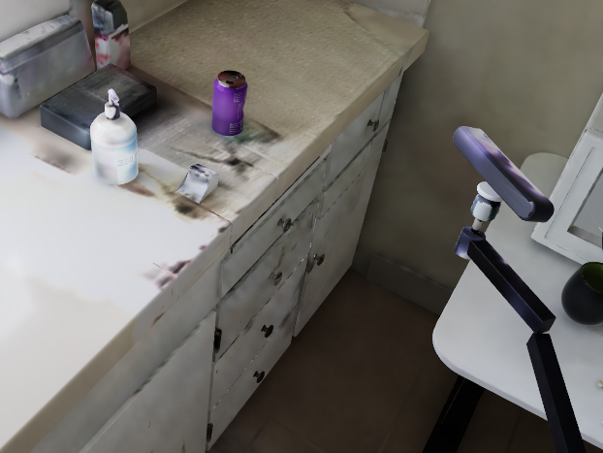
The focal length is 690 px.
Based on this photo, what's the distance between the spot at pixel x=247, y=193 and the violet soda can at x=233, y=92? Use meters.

0.20 meters

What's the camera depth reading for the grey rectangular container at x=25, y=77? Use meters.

1.30 meters

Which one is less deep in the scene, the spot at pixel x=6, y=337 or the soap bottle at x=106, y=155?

the spot at pixel x=6, y=337

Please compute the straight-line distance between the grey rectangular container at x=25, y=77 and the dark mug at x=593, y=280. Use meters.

1.20 meters

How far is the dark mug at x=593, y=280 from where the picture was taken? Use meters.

1.43 meters

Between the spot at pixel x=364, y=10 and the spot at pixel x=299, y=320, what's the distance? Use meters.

0.91 meters

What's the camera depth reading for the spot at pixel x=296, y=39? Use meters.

1.68 meters

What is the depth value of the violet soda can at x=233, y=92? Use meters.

1.30 meters

